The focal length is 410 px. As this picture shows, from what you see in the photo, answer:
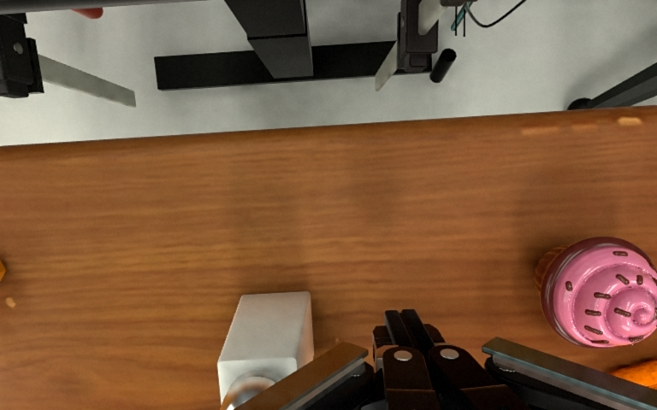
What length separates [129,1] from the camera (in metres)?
0.21

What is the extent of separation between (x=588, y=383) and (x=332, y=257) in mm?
122

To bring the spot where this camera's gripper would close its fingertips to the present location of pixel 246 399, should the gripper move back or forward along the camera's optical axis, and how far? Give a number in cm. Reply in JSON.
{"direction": "back", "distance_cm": 3.8}

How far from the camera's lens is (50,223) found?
0.660 feet

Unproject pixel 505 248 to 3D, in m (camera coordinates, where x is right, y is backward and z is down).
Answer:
(0.089, -0.205, 0.022)

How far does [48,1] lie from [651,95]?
1.04 m

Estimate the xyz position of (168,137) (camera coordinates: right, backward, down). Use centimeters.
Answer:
(-8.0, -20.3, -3.4)

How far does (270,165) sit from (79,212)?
0.10m

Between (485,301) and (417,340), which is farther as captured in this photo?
(485,301)

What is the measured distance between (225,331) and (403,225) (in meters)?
0.11

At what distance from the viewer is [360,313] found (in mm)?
209

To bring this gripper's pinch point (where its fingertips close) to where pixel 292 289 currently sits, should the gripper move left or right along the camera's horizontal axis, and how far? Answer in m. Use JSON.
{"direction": "left", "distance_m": 0.048}

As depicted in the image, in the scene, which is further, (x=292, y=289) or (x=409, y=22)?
(x=409, y=22)

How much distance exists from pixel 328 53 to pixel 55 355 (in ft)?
2.61

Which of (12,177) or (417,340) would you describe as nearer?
(417,340)

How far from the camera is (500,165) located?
0.20 m

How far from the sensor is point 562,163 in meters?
0.20

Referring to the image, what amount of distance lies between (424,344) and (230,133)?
133 mm

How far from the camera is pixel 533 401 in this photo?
10.7cm

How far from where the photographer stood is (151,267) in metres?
0.20

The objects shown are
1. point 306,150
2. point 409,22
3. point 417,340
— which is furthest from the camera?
point 409,22

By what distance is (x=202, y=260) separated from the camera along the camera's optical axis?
0.20m

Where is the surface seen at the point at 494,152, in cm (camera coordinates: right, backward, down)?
(8.1, -19.9, -2.6)

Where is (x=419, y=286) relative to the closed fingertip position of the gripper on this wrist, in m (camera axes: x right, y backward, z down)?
(0.017, -0.039, -0.012)

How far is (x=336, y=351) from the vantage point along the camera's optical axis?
123 millimetres

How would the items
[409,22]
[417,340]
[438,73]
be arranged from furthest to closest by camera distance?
[438,73]
[409,22]
[417,340]

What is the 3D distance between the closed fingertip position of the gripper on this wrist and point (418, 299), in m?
0.04
